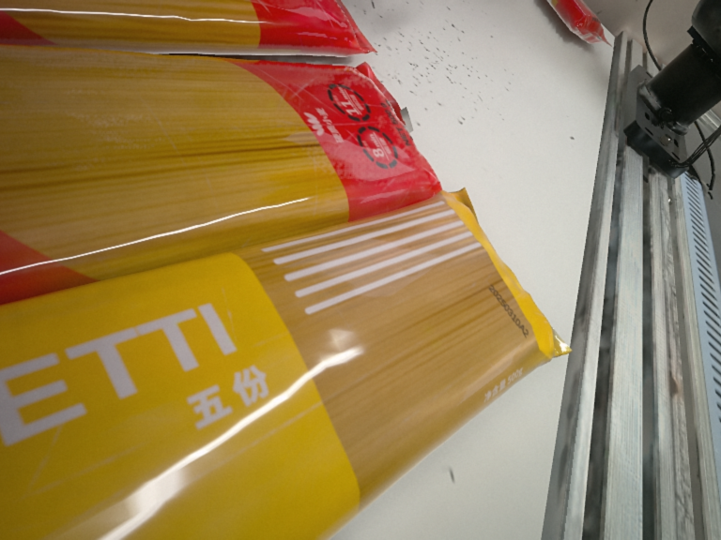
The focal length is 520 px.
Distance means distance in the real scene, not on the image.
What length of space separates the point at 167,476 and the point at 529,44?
49.3cm

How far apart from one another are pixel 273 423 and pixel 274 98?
0.395 ft

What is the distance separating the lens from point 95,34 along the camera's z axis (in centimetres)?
17.9

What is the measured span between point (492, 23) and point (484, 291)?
0.348 metres

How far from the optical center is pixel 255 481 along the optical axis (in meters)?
0.118

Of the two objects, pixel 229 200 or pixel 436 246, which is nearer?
pixel 229 200

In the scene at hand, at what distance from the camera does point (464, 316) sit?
0.607ft

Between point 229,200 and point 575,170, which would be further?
point 575,170

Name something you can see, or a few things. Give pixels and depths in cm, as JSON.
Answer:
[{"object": "red pasta bag", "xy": [570, 11], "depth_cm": 54.2}]

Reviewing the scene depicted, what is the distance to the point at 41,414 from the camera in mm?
100

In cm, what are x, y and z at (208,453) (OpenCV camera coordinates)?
(-3.3, 4.0, 11.4)

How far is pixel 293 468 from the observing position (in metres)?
0.125

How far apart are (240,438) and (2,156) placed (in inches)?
3.39

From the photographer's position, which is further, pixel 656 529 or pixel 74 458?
pixel 656 529

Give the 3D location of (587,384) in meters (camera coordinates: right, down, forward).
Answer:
(0.110, 0.056, 0.243)

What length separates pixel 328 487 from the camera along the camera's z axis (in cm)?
12.8

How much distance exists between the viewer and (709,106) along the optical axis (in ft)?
1.618

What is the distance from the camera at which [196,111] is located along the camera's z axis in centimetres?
16.7
